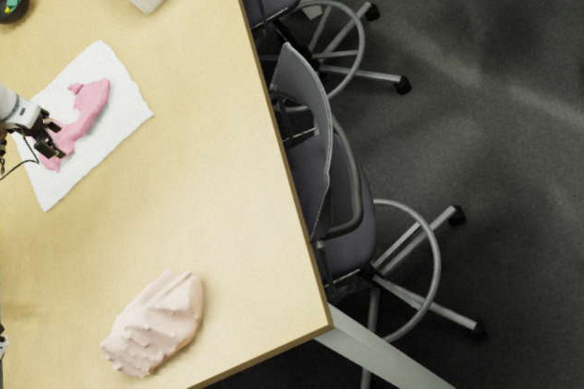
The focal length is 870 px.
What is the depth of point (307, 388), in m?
2.970
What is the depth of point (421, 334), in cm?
288.2
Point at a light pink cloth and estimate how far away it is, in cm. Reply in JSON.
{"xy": [136, 338], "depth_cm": 203.5}
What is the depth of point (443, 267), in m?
2.957
